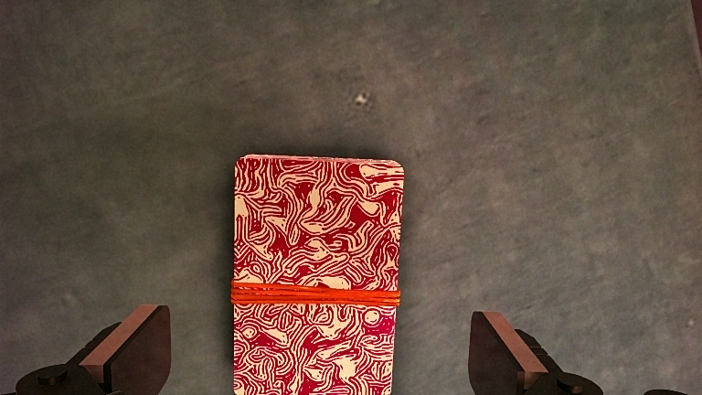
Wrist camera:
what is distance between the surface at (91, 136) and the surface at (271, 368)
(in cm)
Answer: 10.8
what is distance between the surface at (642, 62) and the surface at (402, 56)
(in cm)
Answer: 8.8
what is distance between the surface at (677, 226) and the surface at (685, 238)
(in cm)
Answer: 0.6
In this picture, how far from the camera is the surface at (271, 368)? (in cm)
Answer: 18.8
